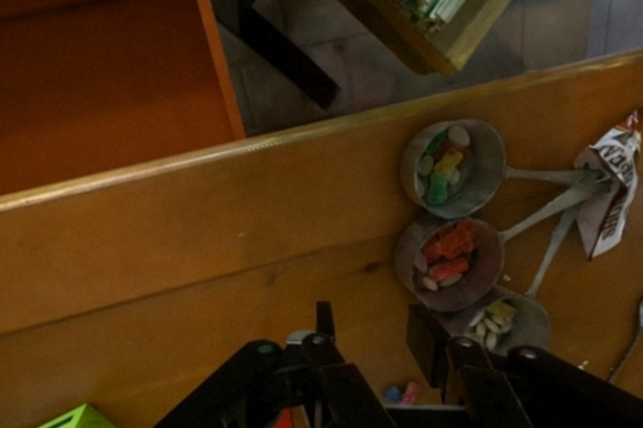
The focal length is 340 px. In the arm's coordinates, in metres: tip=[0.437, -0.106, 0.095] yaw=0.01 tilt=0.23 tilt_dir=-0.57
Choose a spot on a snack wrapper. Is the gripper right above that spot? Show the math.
Snack wrapper: at (610, 208)
Where the gripper would land: (325, 252)
Offset right in the picture ≈ 0.192 m
Offset up in the picture ≈ 0.039 m
Picture right, in the arm's axes = (cos(yaw), sin(yaw)) = (cos(0.01), sin(0.01)) = (1.000, 0.010)
Picture up, in the arm's axes = (-sin(yaw), cos(yaw)) = (-0.010, 1.000)
Move = offset right × picture right + offset up × picture up = 0.192 × (1.000, 0.010) + 0.039 × (-0.010, 1.000) = (0.192, 0.041) m
Goal = tip + move = (0.437, -0.106) + (0.192, 0.041) = (0.629, -0.065) m
Length of the move = √(0.192² + 0.041²) = 0.196 m
Lined up (within 0.02 m)? 0.196 ≥ 0.02, so no
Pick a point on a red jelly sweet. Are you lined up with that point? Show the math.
Red jelly sweet: at (443, 273)
Where the gripper would land: (325, 252)
Offset right in the picture ≈ 0.094 m
Offset up in the picture ≈ -0.018 m
Picture right, in the arm's axes = (cos(yaw), sin(yaw)) = (cos(0.01), sin(0.01)) = (1.000, 0.010)
Picture up, in the arm's axes = (-sin(yaw), cos(yaw)) = (-0.010, 1.000)
Move = offset right × picture right + offset up × picture up = 0.094 × (1.000, 0.010) + (-0.018) × (-0.010, 1.000) = (0.094, -0.017) m
Goal = tip + move = (0.437, -0.106) + (0.094, -0.017) = (0.531, -0.123) m
Length of the move = √(0.094² + (-0.017)²) = 0.096 m
Lined up (within 0.02 m)? 0.096 ≥ 0.02, so no
